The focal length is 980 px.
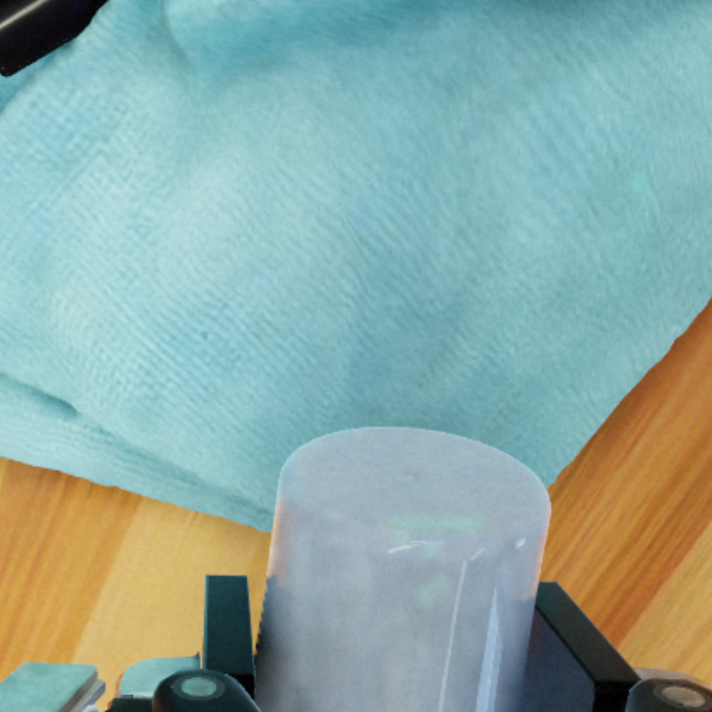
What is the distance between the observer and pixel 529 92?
0.646 ft

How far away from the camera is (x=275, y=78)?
0.602 ft

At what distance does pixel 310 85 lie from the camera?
0.18 meters

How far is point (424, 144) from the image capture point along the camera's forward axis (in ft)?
0.64

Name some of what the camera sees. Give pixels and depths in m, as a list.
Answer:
- blue towel (526,125): 0.198 m

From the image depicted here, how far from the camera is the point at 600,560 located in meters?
0.24

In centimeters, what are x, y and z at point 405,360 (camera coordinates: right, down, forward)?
(0.9, 0.2, 20.3)

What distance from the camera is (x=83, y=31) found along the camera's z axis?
0.17m

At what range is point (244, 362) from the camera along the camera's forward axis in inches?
7.85

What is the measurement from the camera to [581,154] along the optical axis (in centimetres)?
19.8
